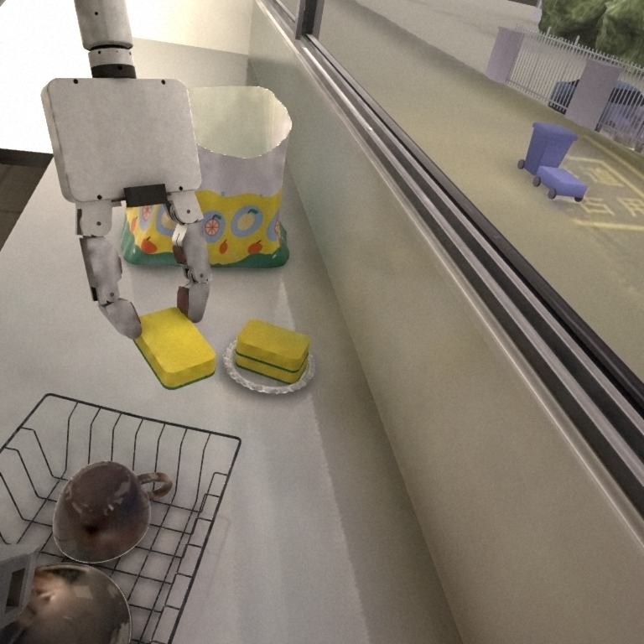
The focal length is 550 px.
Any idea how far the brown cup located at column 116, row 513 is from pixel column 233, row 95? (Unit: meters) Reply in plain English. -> 0.880 m or so.
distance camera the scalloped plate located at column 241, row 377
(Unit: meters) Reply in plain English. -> 0.854 m or so.
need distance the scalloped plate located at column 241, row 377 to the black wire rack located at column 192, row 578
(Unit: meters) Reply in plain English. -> Estimated: 0.368 m.
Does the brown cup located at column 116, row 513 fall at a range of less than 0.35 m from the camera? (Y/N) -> N
